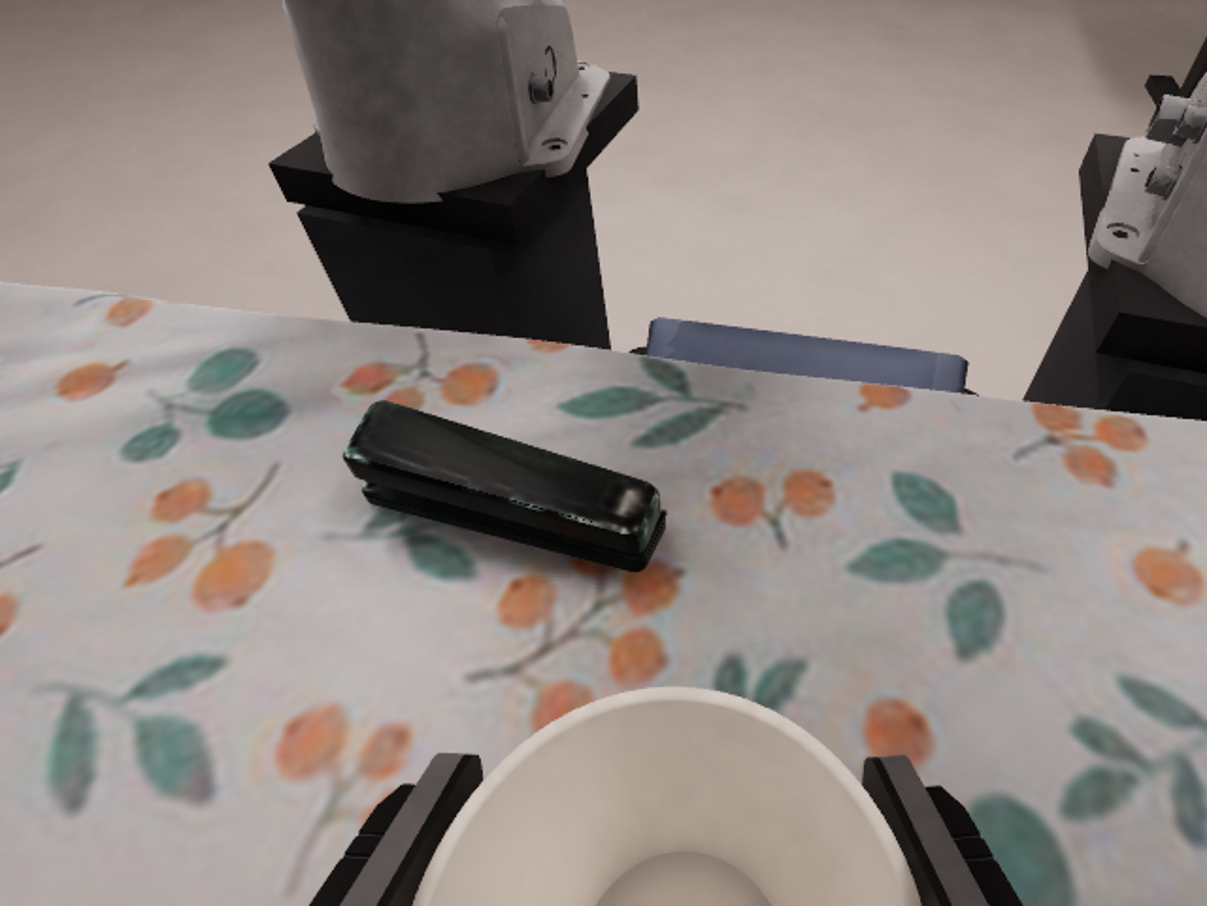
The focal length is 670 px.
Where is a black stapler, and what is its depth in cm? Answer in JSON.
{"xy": [491, 503], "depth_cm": 23.9}
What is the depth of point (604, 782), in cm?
13.4
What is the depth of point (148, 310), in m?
0.362
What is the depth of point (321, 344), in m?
0.344
